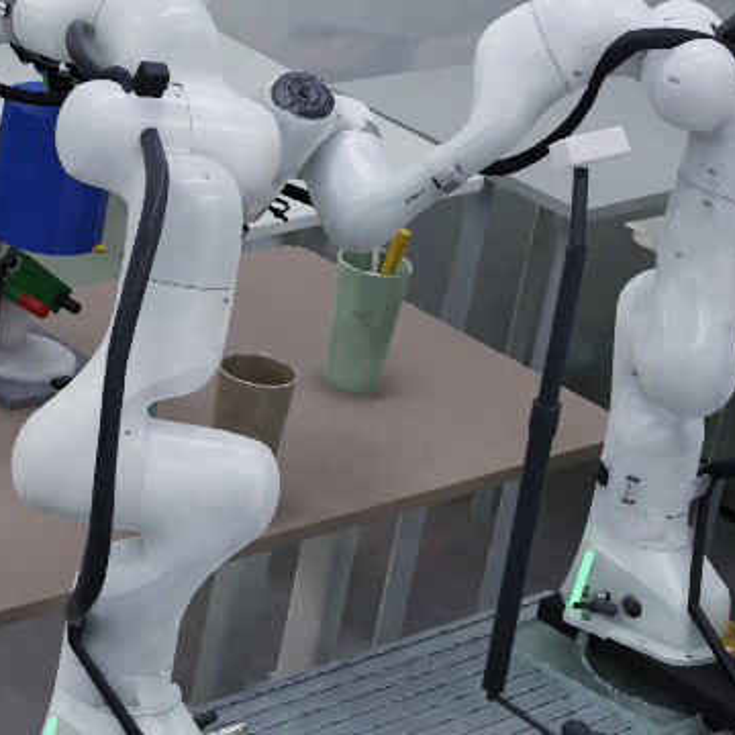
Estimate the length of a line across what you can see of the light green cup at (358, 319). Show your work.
Real size ≈ 7.8 cm
Endpoints: (331, 316), (395, 325)
Size in pixels = sqrt((395 - 331)^2 + (325 - 316)^2) = 65 px
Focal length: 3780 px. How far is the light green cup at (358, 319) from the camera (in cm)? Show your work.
Depth = focal length * real size / size in pixels = 3780 * 7.8 / 65 = 453.6 cm
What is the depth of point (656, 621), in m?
4.278
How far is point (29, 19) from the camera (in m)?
3.829
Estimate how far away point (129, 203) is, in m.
3.613
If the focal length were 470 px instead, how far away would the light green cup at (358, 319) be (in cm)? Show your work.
Depth = focal length * real size / size in pixels = 470 * 7.8 / 65 = 56.4 cm
